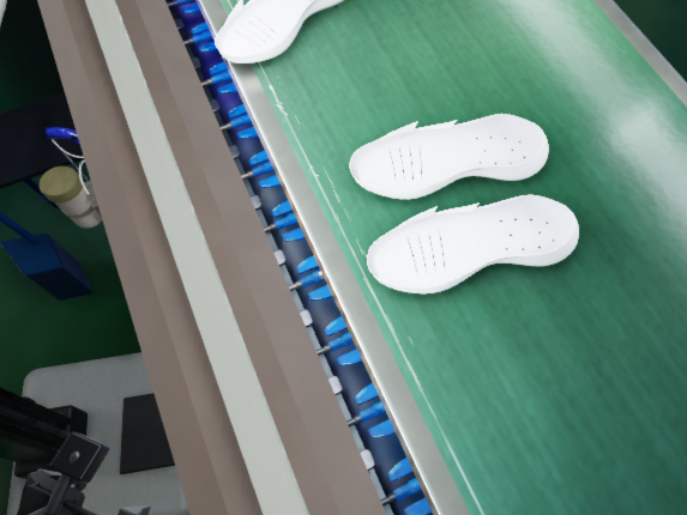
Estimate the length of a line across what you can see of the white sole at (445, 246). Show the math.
Actual size ≈ 24.8 cm
Endpoints: (368, 266), (575, 215)
Apparent size = √((575 − 368)² + (266 − 215)²) = 213 px
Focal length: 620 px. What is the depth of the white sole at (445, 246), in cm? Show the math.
Distance = focal length × actual size / apparent size = 620 × 24.8 / 213 = 72.2 cm
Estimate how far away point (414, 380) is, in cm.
66.4
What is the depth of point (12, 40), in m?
2.530
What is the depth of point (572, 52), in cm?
88.3
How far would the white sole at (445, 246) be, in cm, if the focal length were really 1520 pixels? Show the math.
Distance = focal length × actual size / apparent size = 1520 × 24.8 / 213 = 177.0 cm
